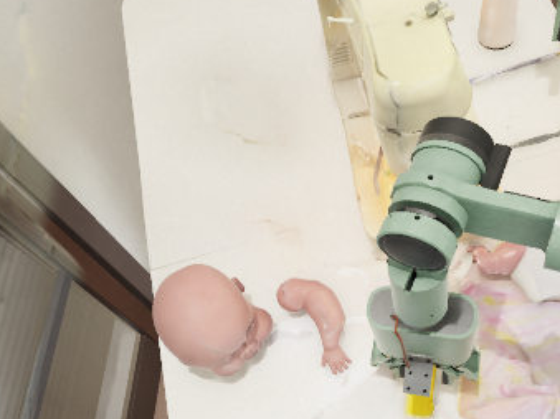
Of the pink striped fabric at (x=503, y=403) and the spot at (x=116, y=230), the camera is farther from the spot at (x=116, y=230).
Measured from the camera, the spot at (x=493, y=18) is nine hundred thirty-seven millimetres away.
Of the two, the pinkish-white cylinder at (x=499, y=4) and the spot at (x=66, y=14), the one nearest the camera is the pinkish-white cylinder at (x=499, y=4).
distance from the pink striped fabric at (x=503, y=403) to the pinkish-white cylinder at (x=499, y=4) is roughly five hundred fifty-four millimetres
